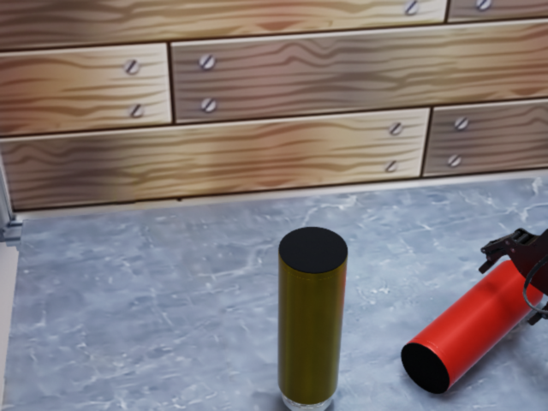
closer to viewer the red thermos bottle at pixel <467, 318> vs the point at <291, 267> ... The point at <291, 267>.
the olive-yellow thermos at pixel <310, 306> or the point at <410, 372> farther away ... The point at <410, 372>.
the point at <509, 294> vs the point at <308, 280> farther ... The point at <509, 294>.
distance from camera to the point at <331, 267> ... 76.1 centimeters.
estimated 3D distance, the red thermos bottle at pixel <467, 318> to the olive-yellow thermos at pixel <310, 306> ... 23.2 centimeters.
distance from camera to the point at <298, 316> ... 79.5 centimeters.
